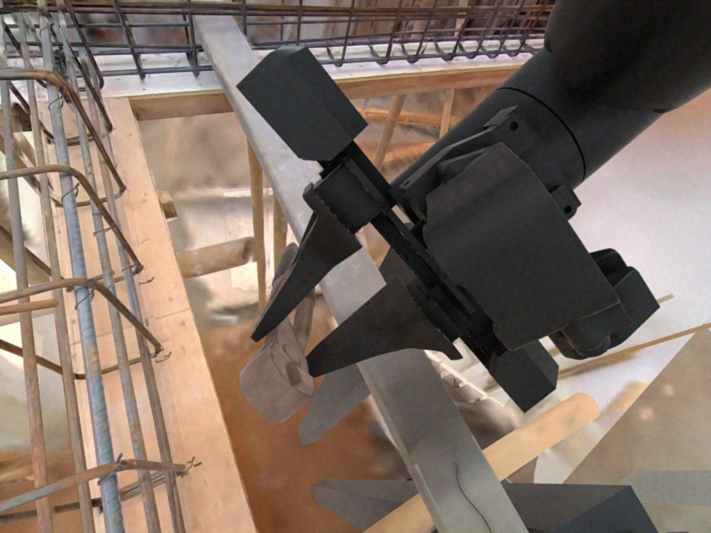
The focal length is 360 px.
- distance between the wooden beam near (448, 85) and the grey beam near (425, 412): 1074 millimeters
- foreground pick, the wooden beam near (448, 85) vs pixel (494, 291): pixel (494, 291)
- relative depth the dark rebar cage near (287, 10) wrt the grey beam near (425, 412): 352 millimeters
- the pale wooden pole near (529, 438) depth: 872 millimeters
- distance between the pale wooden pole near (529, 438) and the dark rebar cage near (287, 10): 1153 millimeters
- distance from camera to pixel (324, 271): 155 millimeters
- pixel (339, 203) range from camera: 141 millimeters
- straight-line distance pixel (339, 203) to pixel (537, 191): 75 millimeters
